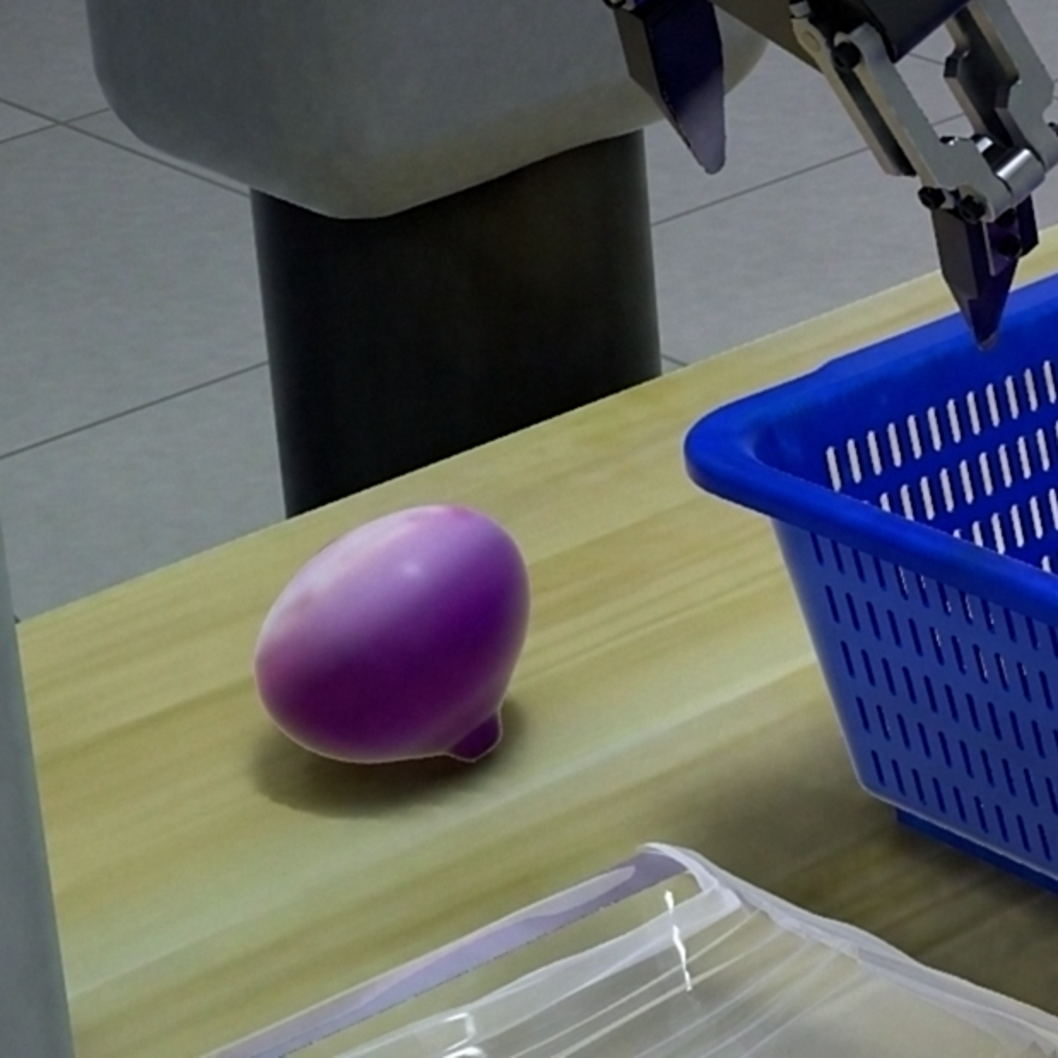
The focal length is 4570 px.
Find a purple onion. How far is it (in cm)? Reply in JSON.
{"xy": [402, 662], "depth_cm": 117.1}
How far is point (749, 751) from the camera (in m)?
1.208
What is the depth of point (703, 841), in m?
1.163
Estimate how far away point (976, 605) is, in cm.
107.1
